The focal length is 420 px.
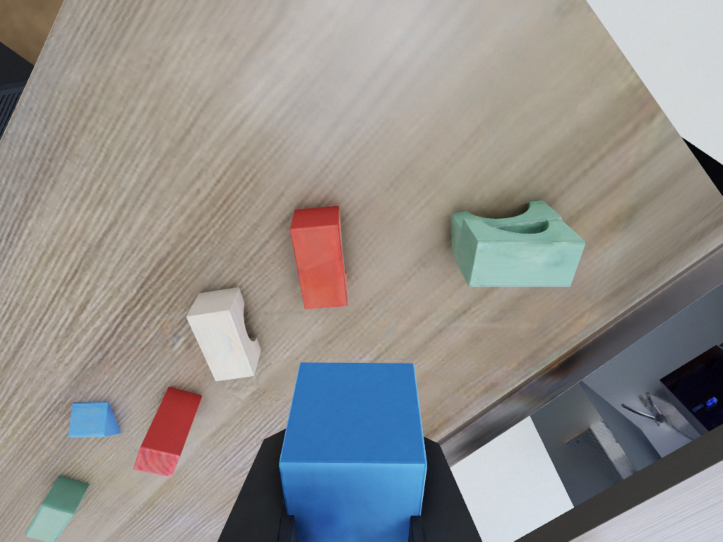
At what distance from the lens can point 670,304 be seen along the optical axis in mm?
325

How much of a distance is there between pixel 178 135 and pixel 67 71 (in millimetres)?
62

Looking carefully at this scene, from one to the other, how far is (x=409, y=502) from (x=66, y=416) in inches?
15.40

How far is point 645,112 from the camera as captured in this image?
25.2 cm

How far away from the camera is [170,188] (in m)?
0.263

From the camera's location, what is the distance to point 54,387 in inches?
13.58

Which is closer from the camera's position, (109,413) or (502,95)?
(502,95)

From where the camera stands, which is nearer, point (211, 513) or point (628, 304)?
point (628, 304)

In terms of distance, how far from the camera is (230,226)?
0.912 feet

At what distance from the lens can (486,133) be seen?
254 mm

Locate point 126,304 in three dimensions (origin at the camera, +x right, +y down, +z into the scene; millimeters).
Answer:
(-172, 25, 306)

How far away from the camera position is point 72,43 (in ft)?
0.723

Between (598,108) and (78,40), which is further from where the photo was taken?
(598,108)

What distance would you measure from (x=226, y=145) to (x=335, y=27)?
0.091 m

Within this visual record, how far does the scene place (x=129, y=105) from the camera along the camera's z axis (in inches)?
9.34

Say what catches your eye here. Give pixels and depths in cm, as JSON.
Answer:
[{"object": "blue triangular block", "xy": [102, 413], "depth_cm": 35.2}, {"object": "blue arch block", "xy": [349, 421], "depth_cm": 9.0}, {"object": "natural wood arch block", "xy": [227, 355], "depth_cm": 29.8}, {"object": "red arch block", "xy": [325, 272], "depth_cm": 26.5}, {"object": "green arch block", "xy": [512, 267], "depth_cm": 23.3}]

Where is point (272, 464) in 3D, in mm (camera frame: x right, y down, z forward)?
(-22, 47, 102)

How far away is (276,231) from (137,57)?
0.404 feet
